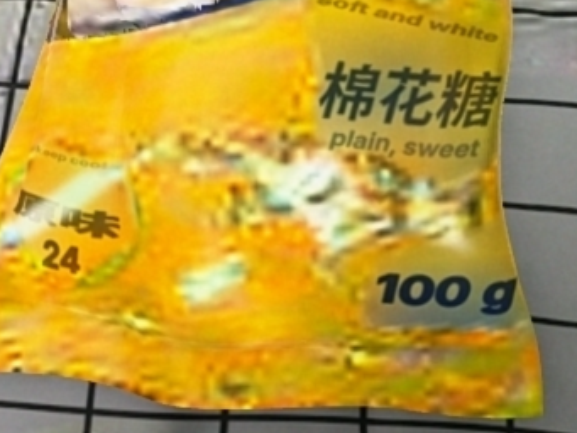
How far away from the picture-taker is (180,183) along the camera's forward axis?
0.099 metres

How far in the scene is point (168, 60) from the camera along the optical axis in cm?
9.3

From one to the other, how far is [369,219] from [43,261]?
3.72 inches

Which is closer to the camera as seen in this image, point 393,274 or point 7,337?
point 393,274

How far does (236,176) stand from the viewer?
0.320 feet

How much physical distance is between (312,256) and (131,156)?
2.16 inches

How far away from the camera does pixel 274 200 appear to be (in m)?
0.098

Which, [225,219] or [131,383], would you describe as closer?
[225,219]

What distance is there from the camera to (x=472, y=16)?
9.3 cm

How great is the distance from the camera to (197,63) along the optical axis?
0.303 ft

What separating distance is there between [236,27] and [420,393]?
0.113 meters

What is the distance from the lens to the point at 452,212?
0.101 m

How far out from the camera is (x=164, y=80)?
94 mm

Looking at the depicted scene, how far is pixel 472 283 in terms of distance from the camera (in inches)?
4.22

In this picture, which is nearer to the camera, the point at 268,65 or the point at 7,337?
the point at 268,65

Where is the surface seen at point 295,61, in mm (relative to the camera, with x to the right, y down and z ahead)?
(2, -40, 90)

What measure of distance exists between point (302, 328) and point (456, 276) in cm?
4.5

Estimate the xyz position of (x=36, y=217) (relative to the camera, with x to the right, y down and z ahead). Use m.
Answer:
(-0.073, -0.001, 0.113)

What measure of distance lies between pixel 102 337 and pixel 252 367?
46 millimetres

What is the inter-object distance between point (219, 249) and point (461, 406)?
0.267ft

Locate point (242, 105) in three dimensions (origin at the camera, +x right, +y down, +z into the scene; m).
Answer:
(-0.012, -0.029, 0.093)
